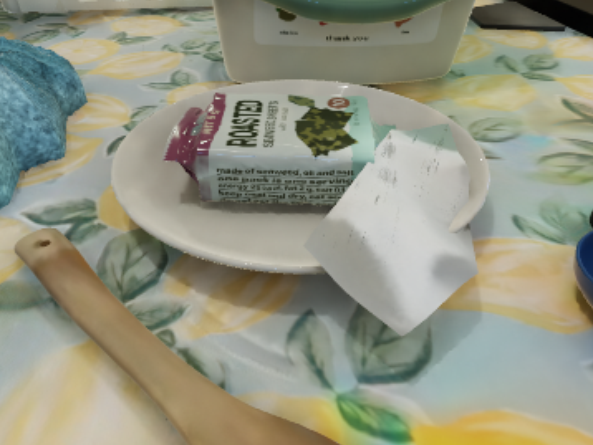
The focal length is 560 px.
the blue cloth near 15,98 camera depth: 35.8 centimetres
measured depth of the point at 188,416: 20.3 centimetres
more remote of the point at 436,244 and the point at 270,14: the point at 270,14
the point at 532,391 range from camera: 23.3 centimetres
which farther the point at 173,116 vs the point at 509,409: the point at 173,116
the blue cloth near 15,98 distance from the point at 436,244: 28.5 centimetres
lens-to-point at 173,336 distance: 25.1 centimetres
